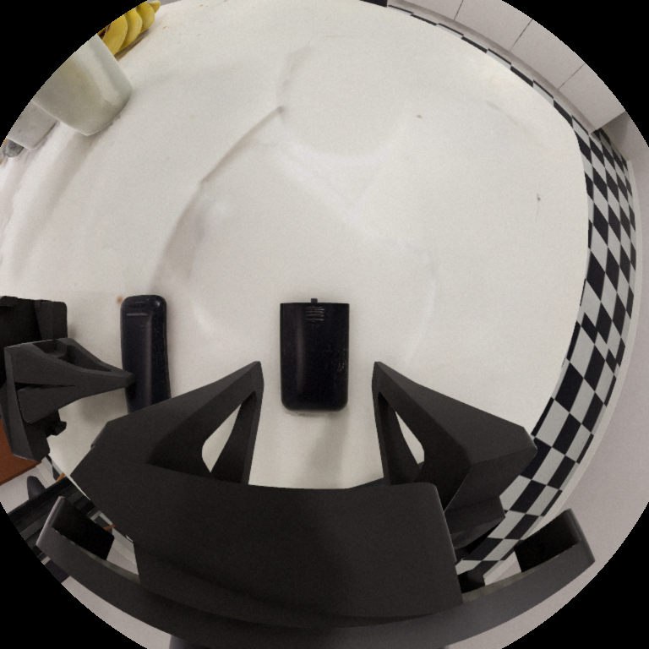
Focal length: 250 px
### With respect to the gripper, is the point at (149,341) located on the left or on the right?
left

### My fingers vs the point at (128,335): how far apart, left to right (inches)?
left: 4.7 in

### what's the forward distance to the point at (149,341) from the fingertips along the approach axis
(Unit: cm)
1.5 cm

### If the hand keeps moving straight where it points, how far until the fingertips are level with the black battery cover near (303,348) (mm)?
16 mm

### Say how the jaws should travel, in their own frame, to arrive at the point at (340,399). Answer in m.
right: 0.012 m / down: 0.022 m / forward: 0.006 m

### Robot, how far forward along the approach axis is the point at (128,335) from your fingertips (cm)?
1.6 cm

